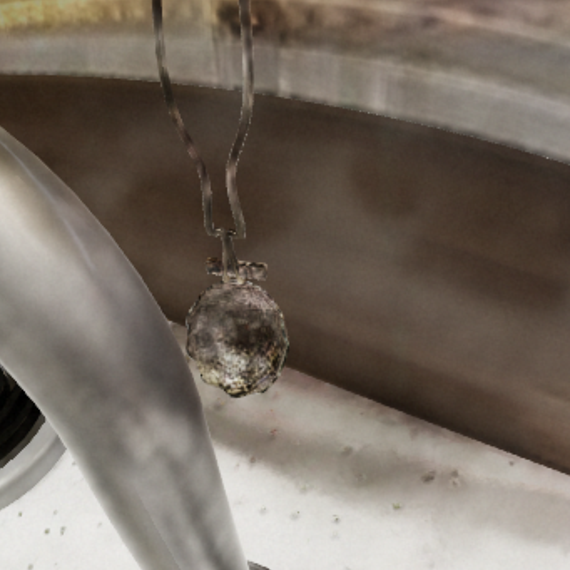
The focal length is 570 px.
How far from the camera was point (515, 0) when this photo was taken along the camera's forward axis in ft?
0.365

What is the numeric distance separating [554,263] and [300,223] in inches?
3.74

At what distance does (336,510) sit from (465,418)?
0.068m

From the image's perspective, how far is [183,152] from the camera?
0.757 feet

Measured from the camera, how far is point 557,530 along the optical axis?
196 mm

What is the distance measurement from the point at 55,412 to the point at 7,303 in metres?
0.014

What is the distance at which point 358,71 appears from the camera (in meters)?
0.144

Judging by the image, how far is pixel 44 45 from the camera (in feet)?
0.660

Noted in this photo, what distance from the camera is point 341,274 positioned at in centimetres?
22.3

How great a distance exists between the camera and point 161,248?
0.276m

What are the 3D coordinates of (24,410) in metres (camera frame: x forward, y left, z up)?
(0.245, 0.123, -0.053)

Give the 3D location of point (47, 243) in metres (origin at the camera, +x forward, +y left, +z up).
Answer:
(0.054, 0.024, 0.005)

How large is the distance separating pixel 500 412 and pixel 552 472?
0.128ft

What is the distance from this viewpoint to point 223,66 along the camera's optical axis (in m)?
0.165

